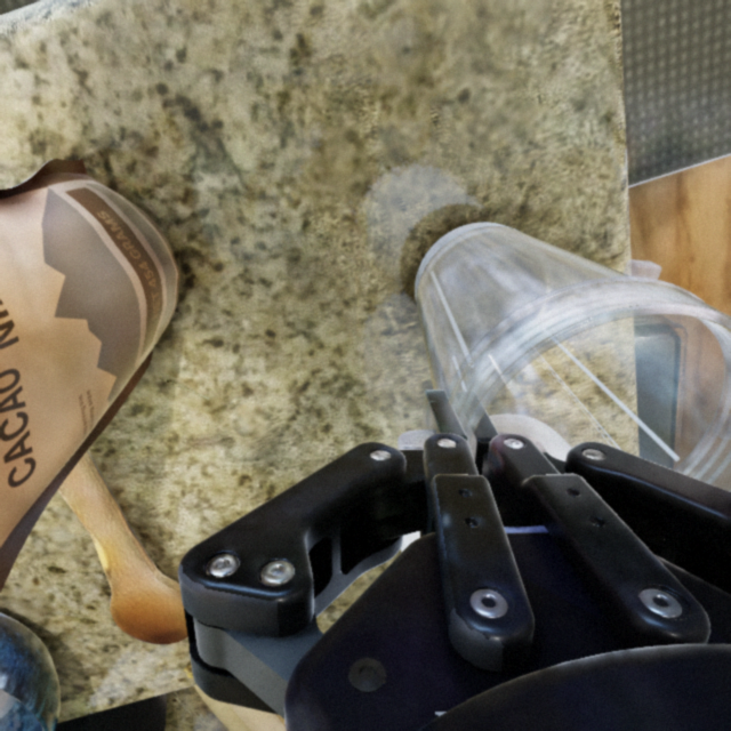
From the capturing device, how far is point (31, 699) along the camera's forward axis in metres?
0.35

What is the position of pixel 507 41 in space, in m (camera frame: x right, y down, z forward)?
(0.070, -0.159, 0.244)

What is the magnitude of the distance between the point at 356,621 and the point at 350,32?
254 mm

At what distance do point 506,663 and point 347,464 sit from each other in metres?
0.06

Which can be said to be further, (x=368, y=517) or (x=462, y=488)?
(x=368, y=517)

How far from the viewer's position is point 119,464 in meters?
0.34

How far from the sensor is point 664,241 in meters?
1.32

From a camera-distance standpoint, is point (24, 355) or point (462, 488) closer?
point (462, 488)

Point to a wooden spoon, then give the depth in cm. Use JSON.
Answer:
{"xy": [151, 602], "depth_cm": 39.5}

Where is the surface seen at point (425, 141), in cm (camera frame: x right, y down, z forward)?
(3.2, -11.8, 26.2)

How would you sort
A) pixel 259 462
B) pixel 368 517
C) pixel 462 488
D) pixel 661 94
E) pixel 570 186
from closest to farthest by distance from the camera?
pixel 462 488, pixel 368 517, pixel 570 186, pixel 259 462, pixel 661 94

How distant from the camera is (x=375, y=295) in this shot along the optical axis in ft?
0.98

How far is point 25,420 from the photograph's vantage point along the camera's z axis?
0.18 m

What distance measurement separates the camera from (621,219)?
11.55 inches

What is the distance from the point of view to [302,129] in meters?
0.25

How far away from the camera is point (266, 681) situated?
0.08m

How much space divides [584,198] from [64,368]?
0.900 ft

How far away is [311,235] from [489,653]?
0.24 meters
